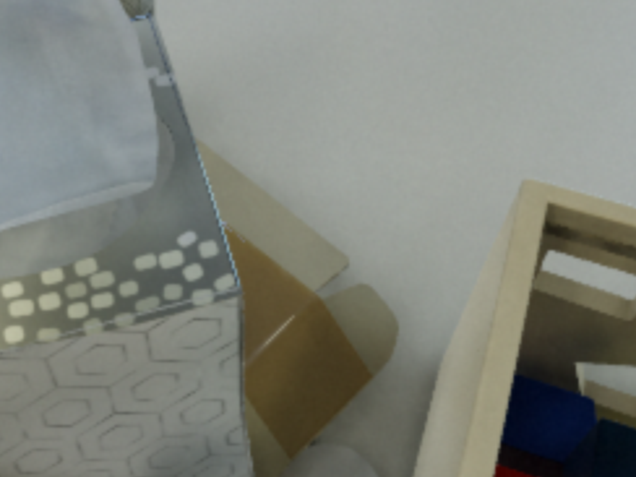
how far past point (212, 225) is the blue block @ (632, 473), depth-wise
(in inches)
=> 3.5 inches
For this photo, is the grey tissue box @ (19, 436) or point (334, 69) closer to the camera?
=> The grey tissue box @ (19, 436)
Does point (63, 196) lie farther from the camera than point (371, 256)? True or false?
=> False
